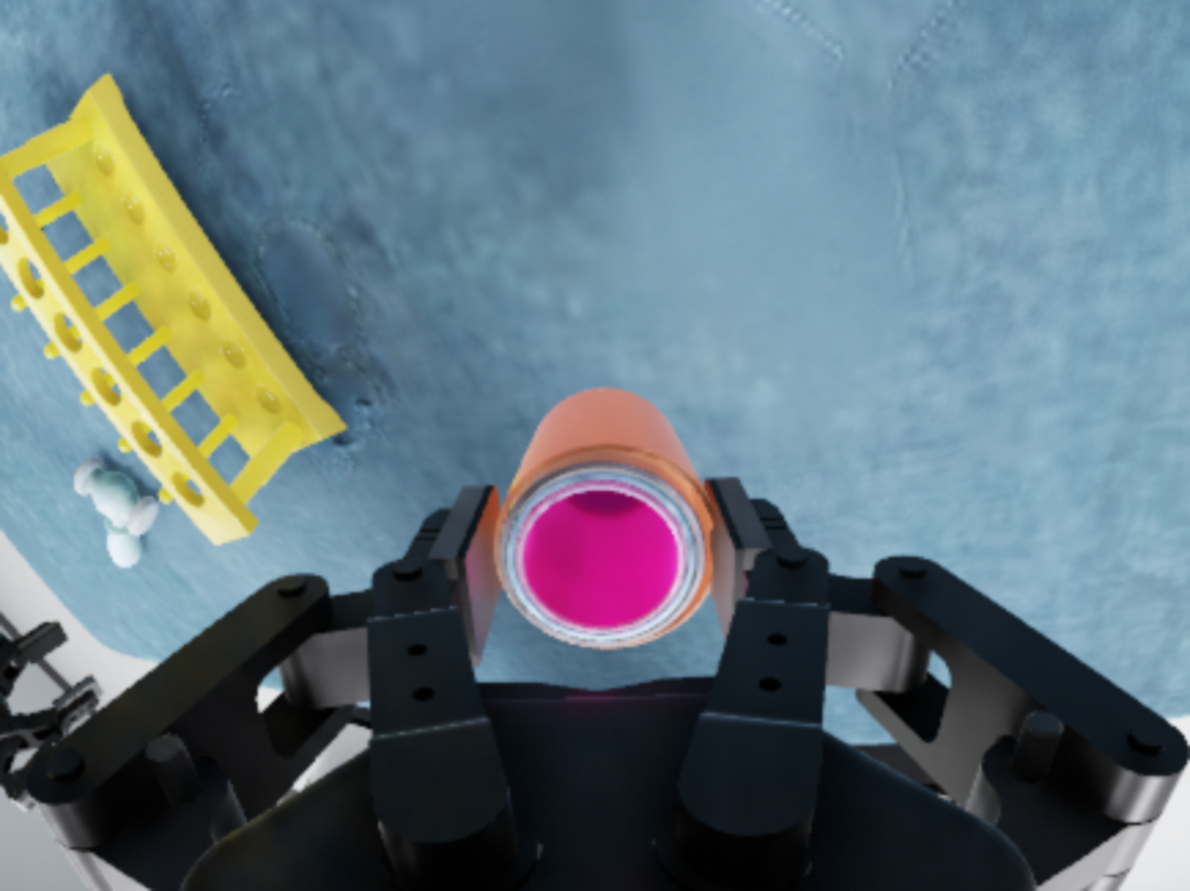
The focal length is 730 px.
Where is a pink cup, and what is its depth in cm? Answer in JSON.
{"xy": [607, 530], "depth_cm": 17.7}
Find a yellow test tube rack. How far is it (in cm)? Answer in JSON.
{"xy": [209, 322], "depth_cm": 33.3}
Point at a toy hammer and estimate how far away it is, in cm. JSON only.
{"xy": [86, 481], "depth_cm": 46.8}
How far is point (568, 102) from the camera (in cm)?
24.0
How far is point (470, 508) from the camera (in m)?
0.137
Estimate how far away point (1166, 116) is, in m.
0.182
